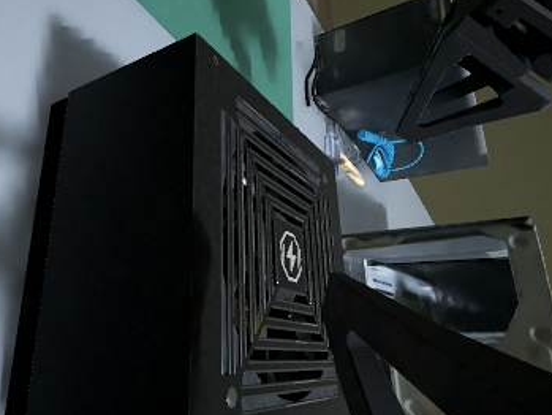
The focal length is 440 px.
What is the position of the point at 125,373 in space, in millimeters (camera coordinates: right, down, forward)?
(-47, 51, 131)

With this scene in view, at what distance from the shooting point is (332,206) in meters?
0.268

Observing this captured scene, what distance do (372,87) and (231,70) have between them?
0.421 metres

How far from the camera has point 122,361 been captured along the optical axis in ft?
0.434

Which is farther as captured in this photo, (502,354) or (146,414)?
(146,414)

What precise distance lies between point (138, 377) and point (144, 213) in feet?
0.170

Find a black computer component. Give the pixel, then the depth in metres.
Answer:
(157,376), 0.126 metres

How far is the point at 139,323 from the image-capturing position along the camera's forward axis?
5.24 inches

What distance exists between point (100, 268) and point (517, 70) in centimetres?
24.6

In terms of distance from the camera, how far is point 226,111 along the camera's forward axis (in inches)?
6.58

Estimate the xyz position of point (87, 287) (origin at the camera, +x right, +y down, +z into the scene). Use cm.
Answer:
(-6.7, 2.9, 14.6)

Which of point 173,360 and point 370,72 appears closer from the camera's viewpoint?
point 173,360

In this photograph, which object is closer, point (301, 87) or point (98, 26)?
point (98, 26)

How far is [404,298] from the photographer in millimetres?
595

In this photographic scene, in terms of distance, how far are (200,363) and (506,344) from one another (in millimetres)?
293

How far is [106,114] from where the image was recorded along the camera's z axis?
0.166 meters

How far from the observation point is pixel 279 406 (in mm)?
169

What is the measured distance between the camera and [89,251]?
15.0 centimetres
